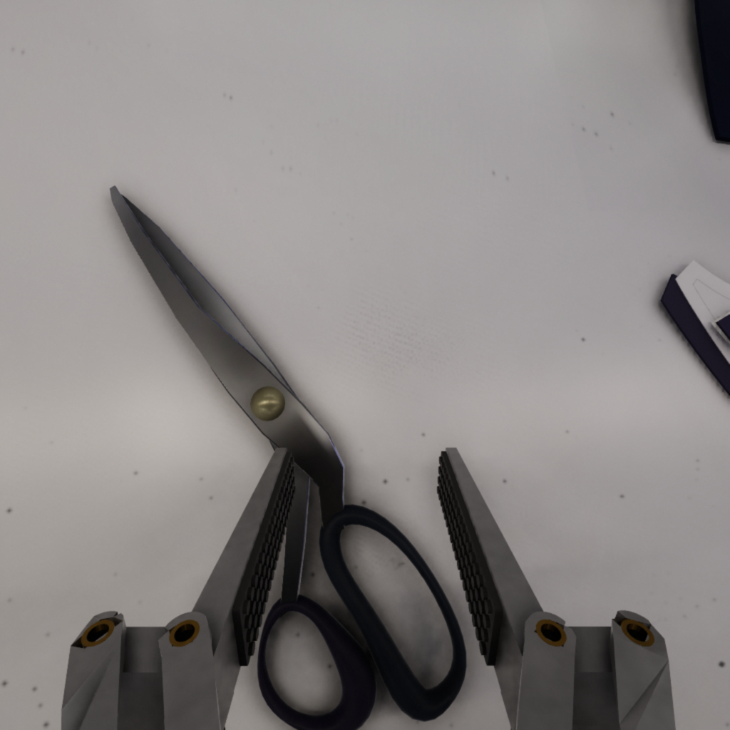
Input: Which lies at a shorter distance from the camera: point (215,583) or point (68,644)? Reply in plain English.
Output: Of the two, point (215,583) and point (68,644), the one nearest the camera is point (215,583).
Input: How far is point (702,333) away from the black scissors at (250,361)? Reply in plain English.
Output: Point (702,333) and the black scissors at (250,361) sit about 10.3 in from each other.
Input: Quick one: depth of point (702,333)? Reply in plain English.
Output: Seen from the camera, point (702,333) lies at a depth of 9.4 in.
